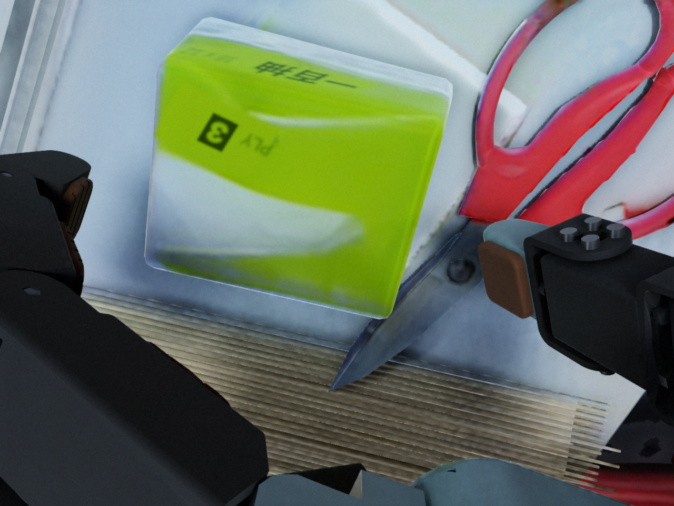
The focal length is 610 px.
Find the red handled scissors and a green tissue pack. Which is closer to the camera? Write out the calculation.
Red handled scissors: at (485, 200), depth ≈ 24.8 cm
Green tissue pack: at (311, 187), depth ≈ 20.7 cm
Compare the depths: 20.7 < 24.8
Answer: green tissue pack
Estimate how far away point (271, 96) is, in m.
0.20
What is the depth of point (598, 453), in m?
0.31
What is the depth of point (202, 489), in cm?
7.0
